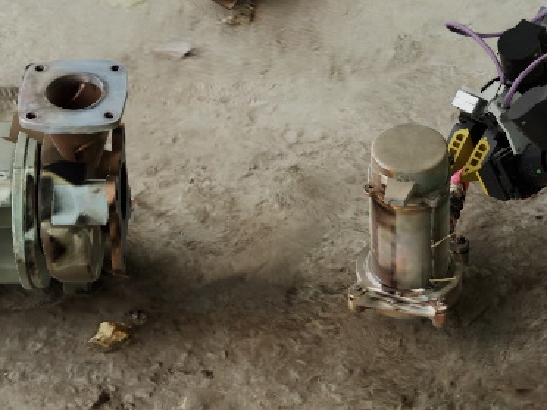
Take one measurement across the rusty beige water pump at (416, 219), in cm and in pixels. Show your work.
Physical size ≈ 27.0 cm
Opposite edges: (402, 318), (430, 128)
Size in pixels = √((430 − 402)² + (318 − 128)²) = 192 px
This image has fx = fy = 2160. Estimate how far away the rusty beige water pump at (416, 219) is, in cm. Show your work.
Depth = focal length × physical size / size in pixels = 2160 × 27.0 / 192 = 303.8 cm
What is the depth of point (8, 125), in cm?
309.2
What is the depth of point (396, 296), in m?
2.979
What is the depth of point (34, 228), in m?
3.004
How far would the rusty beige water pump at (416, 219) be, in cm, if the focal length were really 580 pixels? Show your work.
Depth = focal length × physical size / size in pixels = 580 × 27.0 / 192 = 81.6 cm
